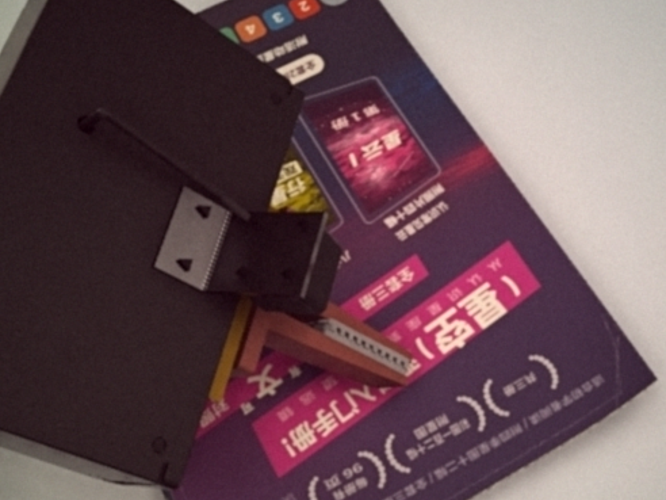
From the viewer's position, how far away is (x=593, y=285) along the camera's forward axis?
0.351m

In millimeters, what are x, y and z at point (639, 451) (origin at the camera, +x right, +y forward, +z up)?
(118, 322, -78)

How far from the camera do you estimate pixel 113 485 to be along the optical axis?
322mm

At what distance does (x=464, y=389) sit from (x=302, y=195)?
10.7 centimetres

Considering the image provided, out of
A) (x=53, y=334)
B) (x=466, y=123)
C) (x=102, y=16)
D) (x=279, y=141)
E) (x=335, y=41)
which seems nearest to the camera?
(x=53, y=334)

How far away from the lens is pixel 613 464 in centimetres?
32.0

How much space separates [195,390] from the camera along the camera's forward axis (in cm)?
24.7

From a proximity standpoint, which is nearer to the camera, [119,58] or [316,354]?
[119,58]

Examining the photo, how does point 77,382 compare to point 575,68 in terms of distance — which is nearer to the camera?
point 77,382

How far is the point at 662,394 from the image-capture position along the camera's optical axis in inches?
13.03

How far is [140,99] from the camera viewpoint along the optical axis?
0.252 meters

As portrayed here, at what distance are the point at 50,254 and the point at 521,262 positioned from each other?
191mm

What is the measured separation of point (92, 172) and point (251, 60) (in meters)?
0.071

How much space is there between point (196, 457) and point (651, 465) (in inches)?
6.84

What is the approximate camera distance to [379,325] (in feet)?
1.106

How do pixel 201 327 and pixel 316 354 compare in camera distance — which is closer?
pixel 201 327

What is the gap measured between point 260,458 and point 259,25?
204mm

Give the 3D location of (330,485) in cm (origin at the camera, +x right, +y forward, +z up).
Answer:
(-0.1, 31.2, -8.8)

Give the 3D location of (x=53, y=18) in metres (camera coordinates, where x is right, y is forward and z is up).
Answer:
(-0.079, 0.240, 0.065)

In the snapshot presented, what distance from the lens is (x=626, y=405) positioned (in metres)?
0.330

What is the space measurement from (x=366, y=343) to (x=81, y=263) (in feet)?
0.371

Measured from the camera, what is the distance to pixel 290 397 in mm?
326

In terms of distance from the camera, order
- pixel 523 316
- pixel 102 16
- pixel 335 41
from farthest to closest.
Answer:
pixel 335 41, pixel 523 316, pixel 102 16
